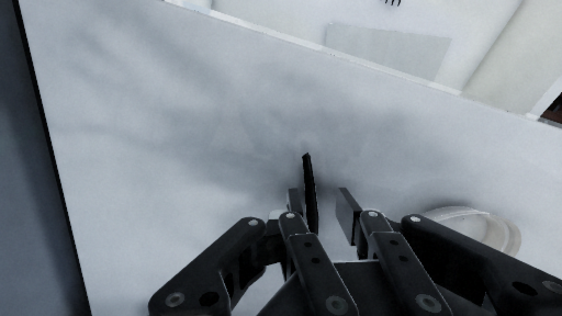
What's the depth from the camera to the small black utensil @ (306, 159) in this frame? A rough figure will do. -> Maybe 15 cm.
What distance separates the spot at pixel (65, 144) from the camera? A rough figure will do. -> The spot at pixel (65, 144) sits about 15 cm away.
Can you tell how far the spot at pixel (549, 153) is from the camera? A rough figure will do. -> That's 16 cm.
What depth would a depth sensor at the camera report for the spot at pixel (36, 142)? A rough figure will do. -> Around 15 cm.
